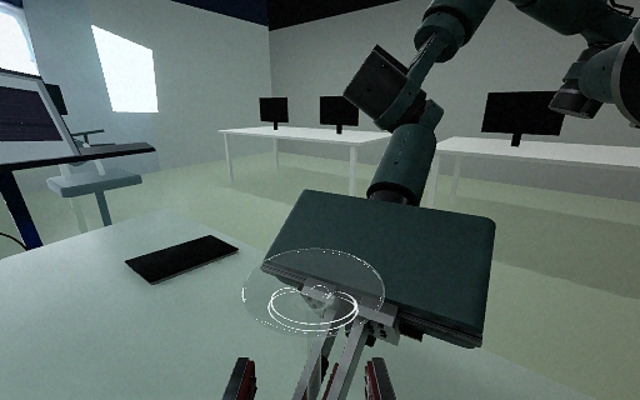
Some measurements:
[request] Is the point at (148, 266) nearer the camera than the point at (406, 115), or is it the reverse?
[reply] the point at (406, 115)
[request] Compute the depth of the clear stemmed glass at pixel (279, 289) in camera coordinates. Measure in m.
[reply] 0.127 m
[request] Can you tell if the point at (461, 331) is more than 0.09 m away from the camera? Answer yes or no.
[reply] yes
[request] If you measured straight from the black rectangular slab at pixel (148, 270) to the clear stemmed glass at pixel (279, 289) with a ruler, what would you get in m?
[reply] 0.576 m
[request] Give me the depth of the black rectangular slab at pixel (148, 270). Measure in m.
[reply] 0.578 m
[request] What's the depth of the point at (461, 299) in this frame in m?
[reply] 0.154 m
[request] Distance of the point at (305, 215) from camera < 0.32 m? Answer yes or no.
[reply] yes
